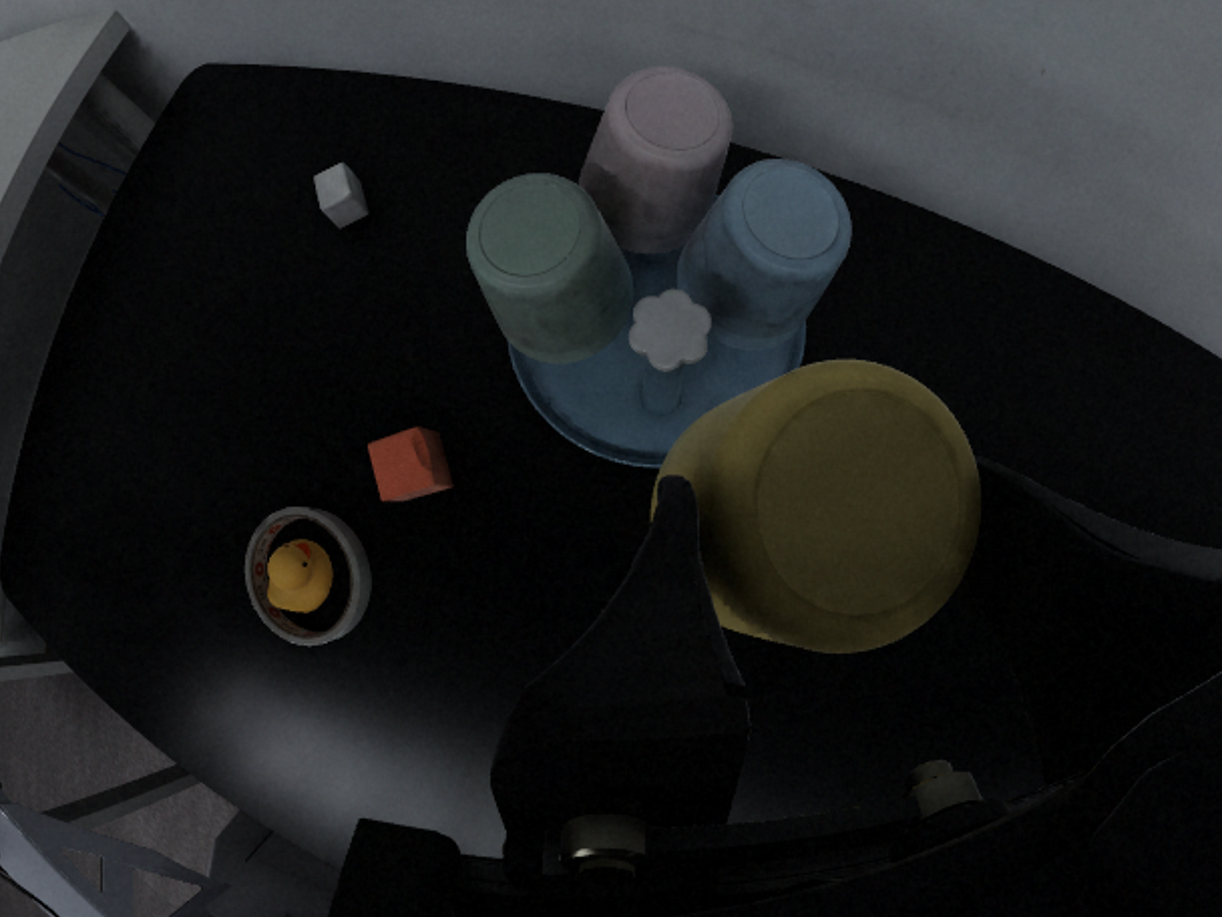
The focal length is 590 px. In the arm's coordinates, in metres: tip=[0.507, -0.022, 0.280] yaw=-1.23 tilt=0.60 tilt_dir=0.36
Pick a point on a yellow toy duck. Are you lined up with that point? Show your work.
Yellow toy duck: pixel (292, 592)
Spot straight below the gripper: (710, 510)
Offset right in the picture ≈ -0.255 m
Offset up in the picture ≈ -0.055 m
Picture right, in the arm's axes = (cos(yaw), sin(yaw)) = (cos(-1.23), sin(-1.23)) = (0.334, -0.942)
Picture up, in the arm's axes = (-sin(yaw), cos(yaw)) = (0.942, 0.334)
Move = offset right · picture right + offset up · picture up = -0.255 · (0.334, -0.942) + (-0.055) · (0.942, 0.334) = (-0.137, 0.222) m
Target = tip + move = (0.507, -0.022) + (-0.137, 0.222) = (0.370, 0.200) m
Length of the move = √((-0.137)² + 0.222²) = 0.261 m
Lined up (within 0.02 m)? 0.261 ≥ 0.02, so no
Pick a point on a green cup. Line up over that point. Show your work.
Green cup: pixel (557, 304)
Spot straight below the gripper: (710, 510)
Offset right in the picture ≈ -0.072 m
Offset up in the picture ≈ 0.084 m
Picture right, in the arm's axes = (cos(yaw), sin(yaw)) = (cos(-1.23), sin(-1.23)) = (0.334, -0.942)
Picture up, in the arm's axes = (-sin(yaw), cos(yaw)) = (0.942, 0.334)
Move = offset right · picture right + offset up · picture up = -0.072 · (0.334, -0.942) + 0.084 · (0.942, 0.334) = (0.055, 0.096) m
Target = tip + move = (0.507, -0.022) + (0.055, 0.096) = (0.562, 0.074) m
Length of the move = √(0.055² + 0.096²) = 0.111 m
Lined up before moving (within 0.02 m)? 0.111 ≥ 0.02, so no
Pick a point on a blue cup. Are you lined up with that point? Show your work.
Blue cup: pixel (790, 258)
Spot straight below the gripper: (710, 510)
Offset right in the picture ≈ 0.021 m
Offset up in the picture ≈ 0.095 m
Picture right, in the arm's axes = (cos(yaw), sin(yaw)) = (cos(-1.23), sin(-1.23)) = (0.334, -0.942)
Picture up, in the arm's axes = (-sin(yaw), cos(yaw)) = (0.942, 0.334)
Move = offset right · picture right + offset up · picture up = 0.021 · (0.334, -0.942) + 0.095 · (0.942, 0.334) = (0.097, 0.012) m
Target = tip + move = (0.507, -0.022) + (0.097, 0.012) = (0.604, -0.010) m
Length of the move = √(0.097² + 0.012²) = 0.098 m
Lined up (within 0.02 m)? 0.098 ≥ 0.02, so no
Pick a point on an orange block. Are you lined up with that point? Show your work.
Orange block: pixel (419, 471)
Spot straight below the gripper: (710, 510)
Offset right in the picture ≈ -0.164 m
Offset up in the picture ≈ 0.023 m
Picture right, in the arm's axes = (cos(yaw), sin(yaw)) = (cos(-1.23), sin(-1.23)) = (0.334, -0.942)
Picture up, in the arm's axes = (-sin(yaw), cos(yaw)) = (0.942, 0.334)
Move = offset right · picture right + offset up · picture up = -0.164 · (0.334, -0.942) + 0.023 · (0.942, 0.334) = (-0.033, 0.162) m
Target = tip + move = (0.507, -0.022) + (-0.033, 0.162) = (0.474, 0.140) m
Length of the move = √((-0.033)² + 0.162²) = 0.165 m
Lined up (within 0.02 m)? 0.165 ≥ 0.02, so no
